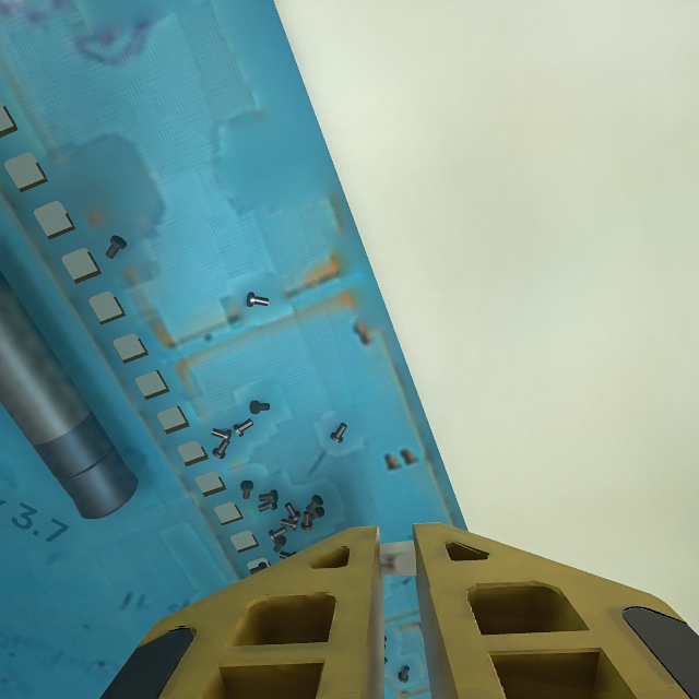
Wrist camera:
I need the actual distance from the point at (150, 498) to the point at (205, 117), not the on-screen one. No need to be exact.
3 inches
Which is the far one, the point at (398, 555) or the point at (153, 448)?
the point at (153, 448)
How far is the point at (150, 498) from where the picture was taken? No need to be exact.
5 inches
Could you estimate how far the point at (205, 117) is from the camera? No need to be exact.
4 inches
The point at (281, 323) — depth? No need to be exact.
4 inches
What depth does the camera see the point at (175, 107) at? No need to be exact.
4 inches
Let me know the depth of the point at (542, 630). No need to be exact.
3 inches
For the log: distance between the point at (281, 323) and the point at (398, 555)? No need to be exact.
2 inches
